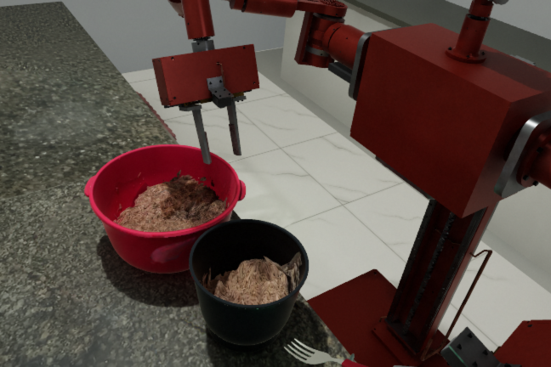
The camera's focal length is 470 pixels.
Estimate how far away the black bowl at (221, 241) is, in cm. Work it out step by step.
True size ~ 22.9 cm
Edges: (215, 339), (267, 221)
Size in pixels = sqrt((267 - 215)**2 + (339 - 221)**2) = 129 px
Depth = focal length * true size / size in pixels = 470 * 22.9 / 129 = 83.4 cm
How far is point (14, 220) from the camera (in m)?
1.055
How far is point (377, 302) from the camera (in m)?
1.618
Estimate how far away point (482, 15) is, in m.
0.759
